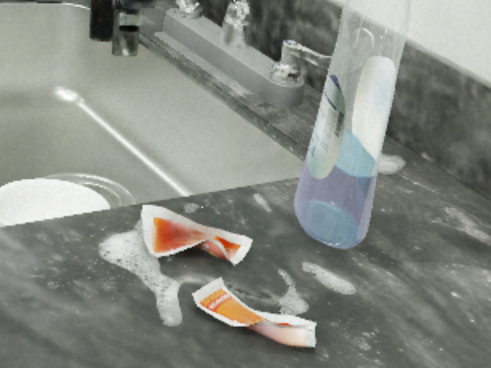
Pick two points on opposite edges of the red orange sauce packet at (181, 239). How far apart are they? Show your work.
True size ≈ 8.0 cm
Edges: (142, 226), (241, 260)
Apparent size = √((241 − 142)² + (260 − 226)²) = 105 px
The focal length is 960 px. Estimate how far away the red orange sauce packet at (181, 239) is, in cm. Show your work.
Depth = focal length × true size / apparent size = 960 × 8.0 / 105 = 73.1 cm
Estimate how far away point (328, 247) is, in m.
0.787
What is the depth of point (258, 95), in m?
1.050
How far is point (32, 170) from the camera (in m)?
1.122
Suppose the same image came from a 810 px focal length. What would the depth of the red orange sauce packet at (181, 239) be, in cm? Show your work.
Depth = focal length × true size / apparent size = 810 × 8.0 / 105 = 61.7 cm
